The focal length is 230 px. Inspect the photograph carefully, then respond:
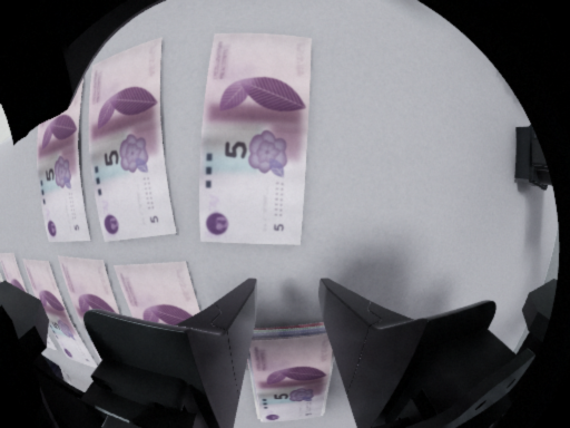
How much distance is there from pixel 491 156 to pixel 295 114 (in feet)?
0.635

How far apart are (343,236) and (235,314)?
0.098m

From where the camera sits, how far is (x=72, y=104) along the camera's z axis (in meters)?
0.102

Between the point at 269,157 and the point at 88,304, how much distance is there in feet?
0.658

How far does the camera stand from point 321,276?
0.488 ft

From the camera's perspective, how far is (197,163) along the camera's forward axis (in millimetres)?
126

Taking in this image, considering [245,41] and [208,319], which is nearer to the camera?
[208,319]

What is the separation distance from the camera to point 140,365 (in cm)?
3.5

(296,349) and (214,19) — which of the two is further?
(296,349)

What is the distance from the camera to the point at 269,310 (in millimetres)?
150

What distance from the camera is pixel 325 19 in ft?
0.372

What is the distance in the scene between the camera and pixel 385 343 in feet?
0.157

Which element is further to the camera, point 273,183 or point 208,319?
point 273,183

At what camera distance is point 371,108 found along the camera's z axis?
0.129m

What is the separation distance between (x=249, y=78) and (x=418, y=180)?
0.436ft

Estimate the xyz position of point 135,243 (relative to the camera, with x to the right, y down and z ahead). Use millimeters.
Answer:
(-104, 20, 131)

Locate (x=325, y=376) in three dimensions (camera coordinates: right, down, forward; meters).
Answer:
(0.035, 0.139, 0.157)
